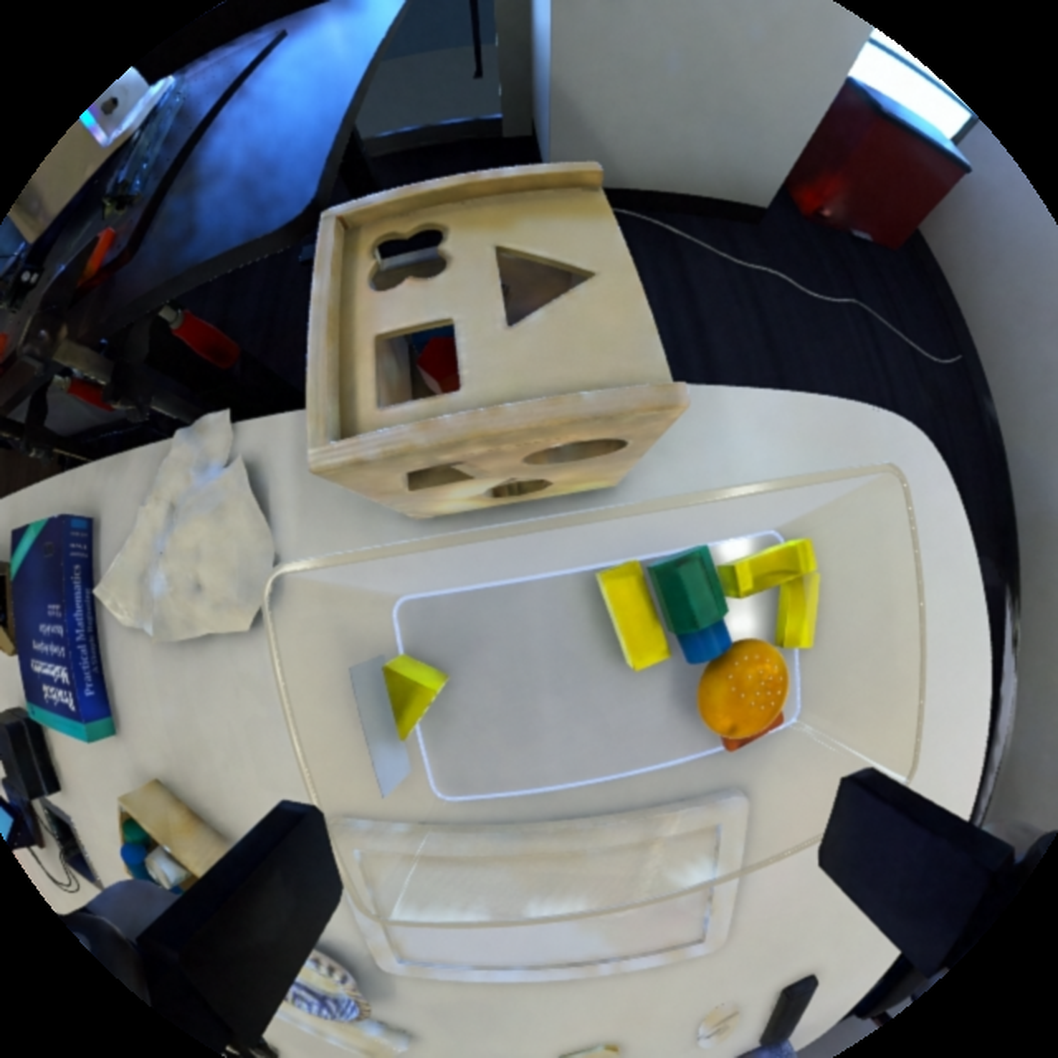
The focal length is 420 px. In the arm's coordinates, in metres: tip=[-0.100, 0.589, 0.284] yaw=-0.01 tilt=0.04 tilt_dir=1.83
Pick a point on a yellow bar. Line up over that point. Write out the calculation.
Yellow bar: at (635, 629)
Where the gripper would land: (548, 639)
Error right in the picture ≈ 0.052 m
Error up in the picture ≈ 0.010 m
Picture right, in the arm's axes = (cos(yaw), sin(yaw)) = (cos(-0.01), sin(-0.01)) = (1.000, -0.010)
Picture up, in the arm's axes = (-sin(yaw), cos(yaw)) = (0.010, 1.000)
Move = error right · picture right + error up · picture up = 0.052 · (1.000, -0.010) + 0.010 · (0.010, 1.000) = (0.052, 0.009) m
Goal = tip + move = (-0.100, 0.589) + (0.052, 0.009) = (-0.048, 0.598) m
Distance to move = √(0.052² + 0.009²) = 0.053 m
Lined up before moving (within 0.02 m)? 0.053 ≥ 0.02, so no
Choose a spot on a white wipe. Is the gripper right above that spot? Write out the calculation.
White wipe: at (172, 546)
Where the gripper would land: (548, 639)
Error right in the picture ≈ -0.299 m
Error up in the picture ≈ 0.056 m
Picture right, in the arm's axes = (cos(yaw), sin(yaw)) = (cos(-0.01), sin(-0.01)) = (1.000, -0.010)
Picture up, in the arm's axes = (-sin(yaw), cos(yaw)) = (0.010, 1.000)
Move = error right · picture right + error up · picture up = -0.299 · (1.000, -0.010) + 0.056 · (0.010, 1.000) = (-0.298, 0.059) m
Goal = tip + move = (-0.100, 0.589) + (-0.298, 0.059) = (-0.398, 0.648) m
Distance to move = √((-0.298)² + 0.059²) = 0.304 m
Lined up (within 0.02 m)? 0.304 ≥ 0.02, so no
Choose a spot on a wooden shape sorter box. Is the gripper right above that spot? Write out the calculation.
Wooden shape sorter box: at (548, 347)
Where the gripper would land: (548, 639)
Error right in the picture ≈ -0.004 m
Error up in the picture ≈ 0.130 m
Picture right, in the arm's axes = (cos(yaw), sin(yaw)) = (cos(-0.01), sin(-0.01)) = (1.000, -0.010)
Picture up, in the arm's axes = (-sin(yaw), cos(yaw)) = (0.010, 1.000)
Move = error right · picture right + error up · picture up = -0.004 · (1.000, -0.010) + 0.130 · (0.010, 1.000) = (-0.003, 0.130) m
Goal = tip + move = (-0.100, 0.589) + (-0.003, 0.130) = (-0.103, 0.719) m
Distance to move = √((-0.003)² + 0.130²) = 0.130 m
Lined up (within 0.02 m)? 0.130 ≥ 0.02, so no
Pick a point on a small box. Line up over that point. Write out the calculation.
Small box: at (187, 845)
Where the gripper would land: (548, 639)
Error right in the picture ≈ -0.320 m
Error up in the picture ≈ -0.218 m
Picture right, in the arm's axes = (cos(yaw), sin(yaw)) = (cos(-0.01), sin(-0.01)) = (1.000, -0.010)
Picture up, in the arm's axes = (-sin(yaw), cos(yaw)) = (0.010, 1.000)
Move = error right · picture right + error up · picture up = -0.320 · (1.000, -0.010) + (-0.218) · (0.010, 1.000) = (-0.322, -0.215) m
Goal = tip + move = (-0.100, 0.589) + (-0.322, -0.215) = (-0.422, 0.374) m
Distance to move = √((-0.322)² + (-0.215)²) = 0.387 m
Lined up before moving (within 0.02 m)? 0.387 ≥ 0.02, so no
